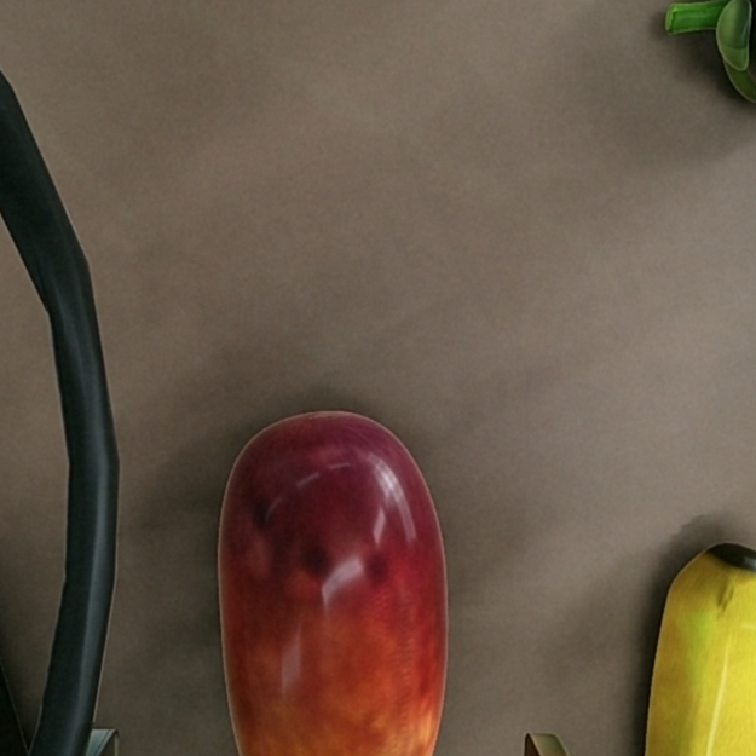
What forward distance along the tool axis separates the fingertips from the yellow banana in centimeters?
3.0 centimetres
Which way, and how far, should the hand shift sideways to be centered on the yellow banana in centimeters?
Right: 11.2 centimetres
Estimate how far the spot at pixel x=662, y=90 sits to the left or right of the gripper tips. Use centimeters.
Right: 11.1 centimetres
Up or down, in the image from the gripper's camera, to point the fingers at the spot at pixel x=662, y=90?
Up
